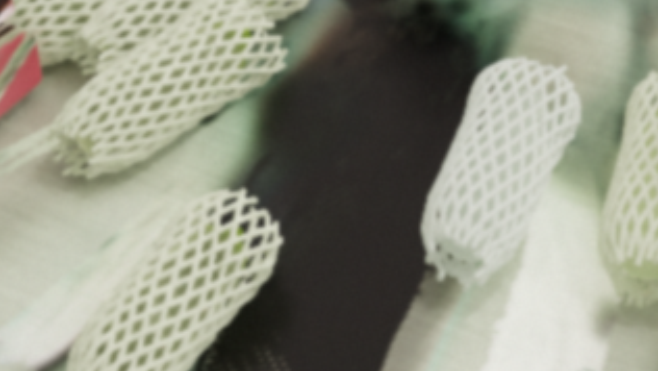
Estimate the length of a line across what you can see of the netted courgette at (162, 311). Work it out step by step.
True size ≈ 8.2 cm
Endpoints: (124, 277), (205, 349)
Size in pixels = √((205 − 124)² + (349 − 277)²) = 108 px
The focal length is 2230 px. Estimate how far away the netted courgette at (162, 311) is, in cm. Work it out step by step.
Distance from the camera = focal length × true size ÷ size in pixels = 2230 × 8.2 ÷ 108 = 169.3 cm
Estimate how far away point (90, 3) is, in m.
2.008
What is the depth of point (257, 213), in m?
1.732
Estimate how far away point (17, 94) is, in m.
1.967
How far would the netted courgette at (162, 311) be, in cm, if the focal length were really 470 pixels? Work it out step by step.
Distance from the camera = focal length × true size ÷ size in pixels = 470 × 8.2 ÷ 108 = 35.7 cm
